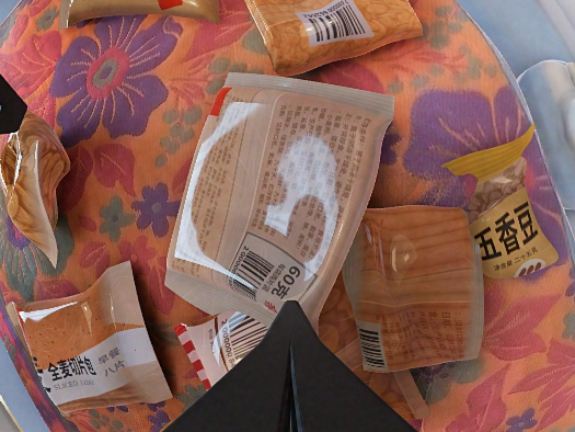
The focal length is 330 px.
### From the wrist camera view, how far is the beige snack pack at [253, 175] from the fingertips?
Something like 7.4 cm.

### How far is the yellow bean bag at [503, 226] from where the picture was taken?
I'd say 15.0 cm.

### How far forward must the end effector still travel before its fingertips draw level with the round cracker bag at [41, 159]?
The round cracker bag at [41, 159]: 7.5 cm.

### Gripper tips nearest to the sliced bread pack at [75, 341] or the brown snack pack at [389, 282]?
Go with the brown snack pack.

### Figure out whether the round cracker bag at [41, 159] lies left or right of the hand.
The answer is left.

